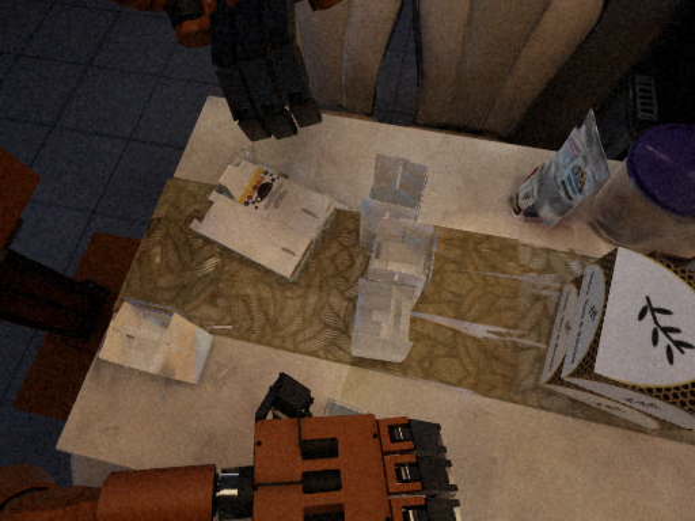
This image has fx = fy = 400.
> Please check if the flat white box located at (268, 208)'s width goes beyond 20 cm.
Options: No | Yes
Yes
